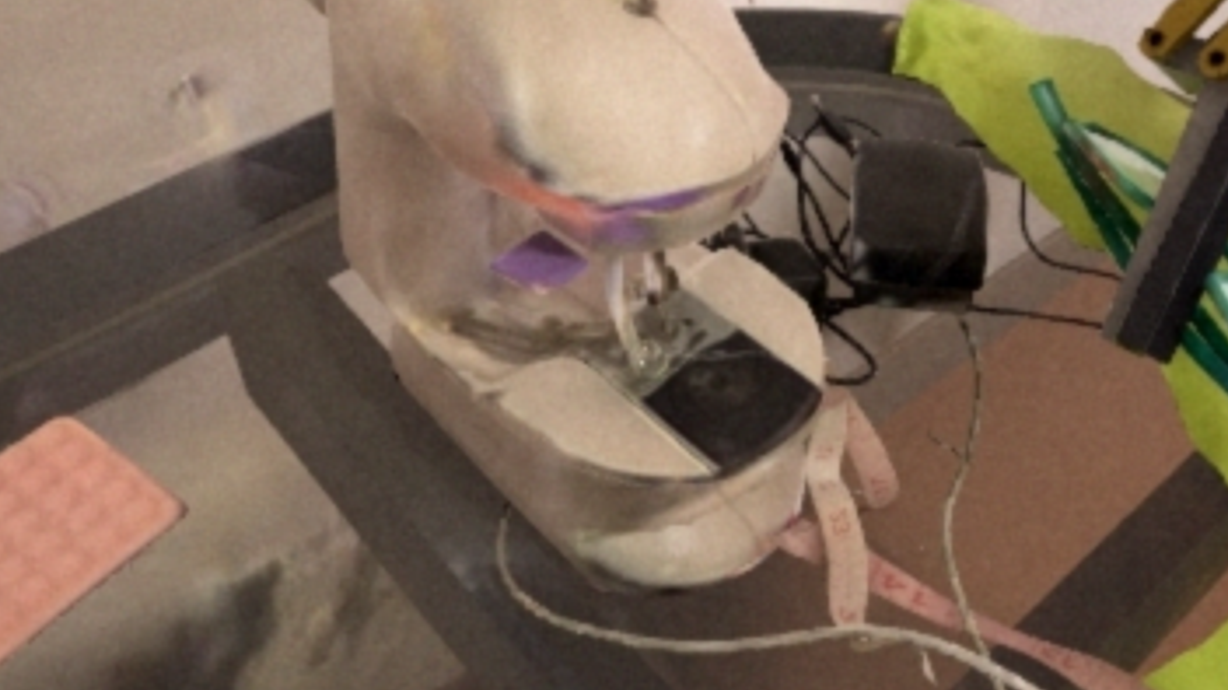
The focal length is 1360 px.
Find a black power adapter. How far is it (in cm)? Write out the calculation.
Pixel: (928, 194)
Edge pixels: (850, 221), (985, 230)
Apparent size = sqrt((985 - 850)^2 + (230 - 221)^2) = 135 px
True size: about 5.0 cm
Distance from the camera = focal length * true size / apparent size = 1360 * 5.0 / 135 = 50.4 cm
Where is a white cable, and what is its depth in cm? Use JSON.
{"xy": [918, 639], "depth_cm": 31.3}
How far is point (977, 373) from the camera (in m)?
0.494
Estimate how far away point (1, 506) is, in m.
0.431
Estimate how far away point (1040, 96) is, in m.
0.408
